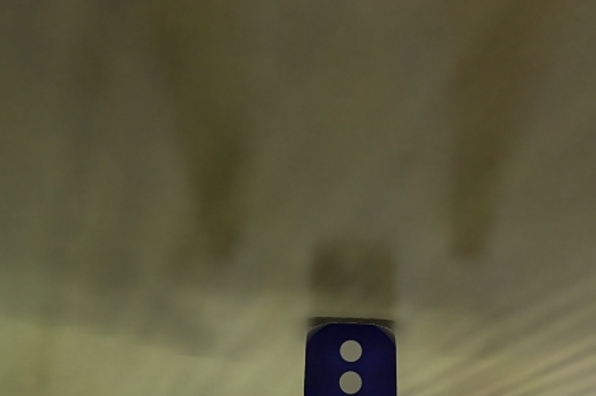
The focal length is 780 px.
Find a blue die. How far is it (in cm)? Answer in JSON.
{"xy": [362, 366], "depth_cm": 10.1}
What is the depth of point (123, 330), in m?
0.110
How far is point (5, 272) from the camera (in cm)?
9.3
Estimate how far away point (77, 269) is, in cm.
9.2
